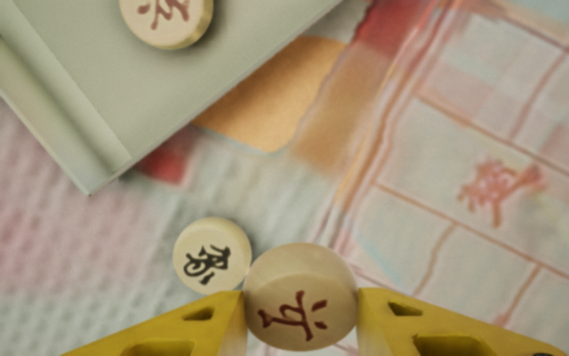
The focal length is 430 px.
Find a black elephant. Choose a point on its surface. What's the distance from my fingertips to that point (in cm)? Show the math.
Where the fingertips would meet: pixel (301, 307), depth ≈ 9.5 cm
Black elephant: pixel (216, 253), depth ≈ 14.3 cm
Forward = object depth - fingertip depth = 14.3 - 9.5 = 4.8 cm
Right of the fingertips ≈ -2.6 cm
Down from the fingertips ≈ -0.4 cm
Total distance = √(forward² + right² + down²) = √(4.8² + (-2.6)² + (-0.4)²) = 5.5 cm
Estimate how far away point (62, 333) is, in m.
0.172
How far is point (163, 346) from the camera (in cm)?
7.1
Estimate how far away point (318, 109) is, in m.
0.136
